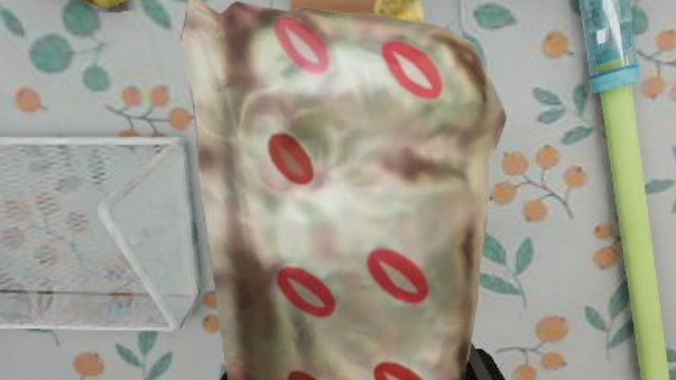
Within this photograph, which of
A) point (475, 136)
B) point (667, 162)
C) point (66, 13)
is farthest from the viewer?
point (66, 13)

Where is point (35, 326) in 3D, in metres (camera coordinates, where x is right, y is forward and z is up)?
(-0.241, 0.279, -0.112)

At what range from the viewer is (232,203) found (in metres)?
0.101

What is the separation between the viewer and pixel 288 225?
100mm

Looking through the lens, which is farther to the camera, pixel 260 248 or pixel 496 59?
pixel 496 59

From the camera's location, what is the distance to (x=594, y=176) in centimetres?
25.1

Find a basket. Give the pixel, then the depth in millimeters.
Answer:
[19, 231], 313 millimeters

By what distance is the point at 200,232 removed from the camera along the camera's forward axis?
29.6 cm

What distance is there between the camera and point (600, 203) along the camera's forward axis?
0.831 feet

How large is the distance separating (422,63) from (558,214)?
24.3cm

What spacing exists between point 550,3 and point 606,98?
87 millimetres

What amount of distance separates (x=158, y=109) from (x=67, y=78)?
0.078m

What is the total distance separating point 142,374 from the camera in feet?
1.052

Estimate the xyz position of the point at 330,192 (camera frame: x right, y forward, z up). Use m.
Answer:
(-0.001, 0.099, -0.001)

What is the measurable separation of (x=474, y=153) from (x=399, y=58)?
0.125ft

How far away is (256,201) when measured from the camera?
10.2 centimetres

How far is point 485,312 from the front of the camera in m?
0.276
